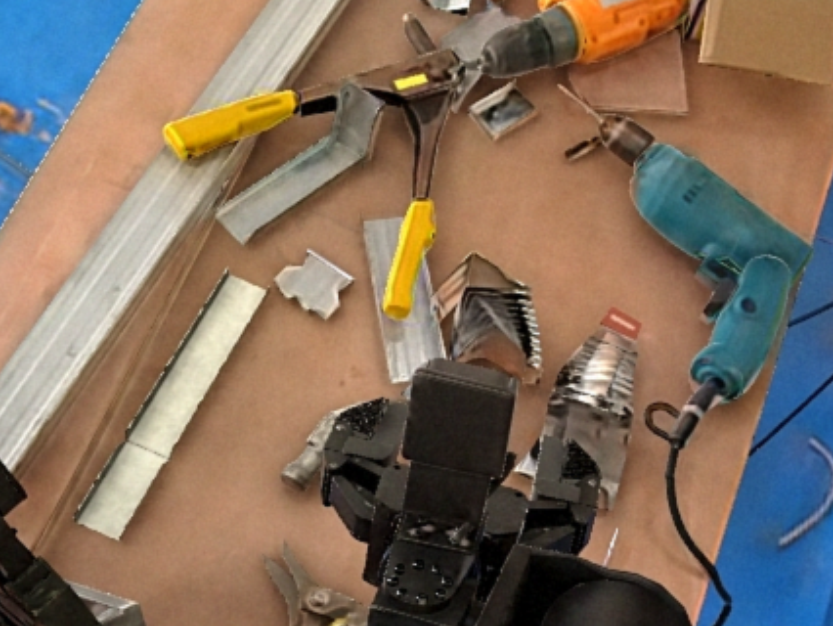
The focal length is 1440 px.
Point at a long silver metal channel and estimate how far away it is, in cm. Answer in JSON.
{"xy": [133, 268], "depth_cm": 108.0}
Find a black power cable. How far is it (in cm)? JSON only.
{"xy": [675, 517], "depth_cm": 108.0}
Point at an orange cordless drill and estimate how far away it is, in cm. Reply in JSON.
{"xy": [605, 16], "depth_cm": 123.1}
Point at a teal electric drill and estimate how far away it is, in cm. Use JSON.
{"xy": [742, 339], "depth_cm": 112.6}
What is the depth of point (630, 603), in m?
0.707
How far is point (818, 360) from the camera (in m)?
2.029
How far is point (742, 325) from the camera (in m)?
1.130
